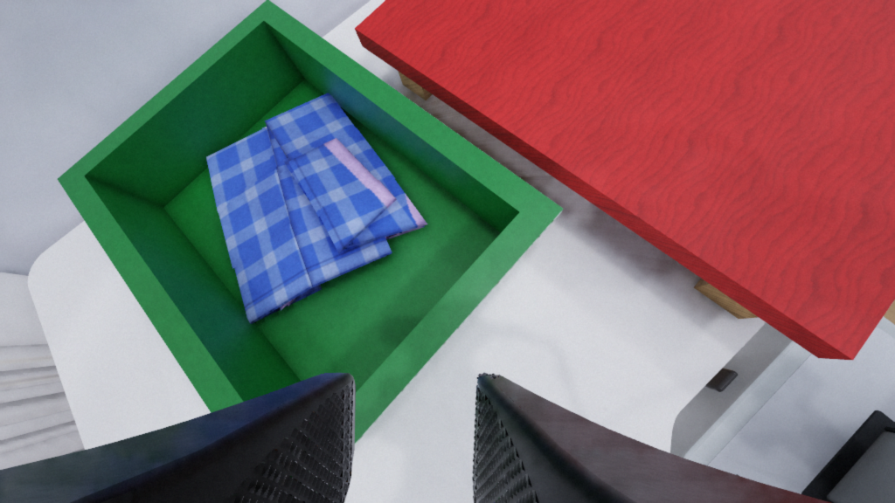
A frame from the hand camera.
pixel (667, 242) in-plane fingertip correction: Right 160 mm, up 47 mm
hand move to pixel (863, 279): Right 261 mm, up 23 mm, forward 118 mm
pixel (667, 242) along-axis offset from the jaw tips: 144 mm
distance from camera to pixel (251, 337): 285 mm
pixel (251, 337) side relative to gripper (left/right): Left
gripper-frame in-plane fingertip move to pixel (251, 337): Left 175 mm, down 37 mm
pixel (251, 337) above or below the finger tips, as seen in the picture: Above
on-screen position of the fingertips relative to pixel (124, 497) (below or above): Above
